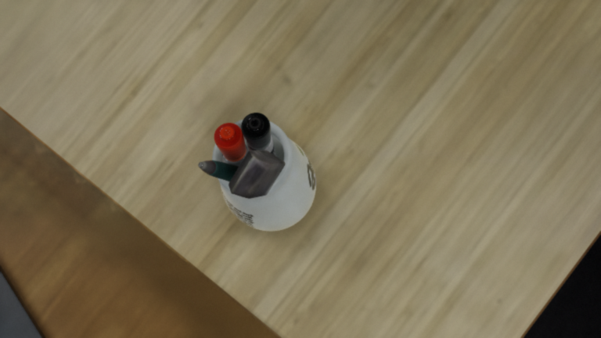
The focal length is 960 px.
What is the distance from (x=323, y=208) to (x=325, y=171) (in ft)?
0.094

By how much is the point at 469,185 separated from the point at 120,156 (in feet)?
0.887

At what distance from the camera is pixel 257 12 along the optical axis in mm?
776

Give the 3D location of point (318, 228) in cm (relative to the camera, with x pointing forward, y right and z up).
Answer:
(72.2, 1.4, -4.5)

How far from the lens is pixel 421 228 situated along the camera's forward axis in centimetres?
71.2

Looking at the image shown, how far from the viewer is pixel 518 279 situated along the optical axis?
693mm

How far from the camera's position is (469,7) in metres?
0.753

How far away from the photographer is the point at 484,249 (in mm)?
702

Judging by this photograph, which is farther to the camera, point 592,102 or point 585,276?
point 585,276

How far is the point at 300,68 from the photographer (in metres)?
0.758

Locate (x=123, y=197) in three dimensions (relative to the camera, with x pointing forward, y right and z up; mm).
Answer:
(749, -138, -22)

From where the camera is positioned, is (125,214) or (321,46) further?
(125,214)

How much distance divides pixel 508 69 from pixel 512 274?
158mm

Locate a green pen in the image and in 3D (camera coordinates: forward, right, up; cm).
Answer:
[225, 169], at (61.3, -4.7, 0.0)

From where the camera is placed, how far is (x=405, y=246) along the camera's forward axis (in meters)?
0.710

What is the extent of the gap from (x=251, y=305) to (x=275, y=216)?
0.081 m

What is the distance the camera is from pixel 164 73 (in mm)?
772

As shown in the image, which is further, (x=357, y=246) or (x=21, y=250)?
(x=21, y=250)
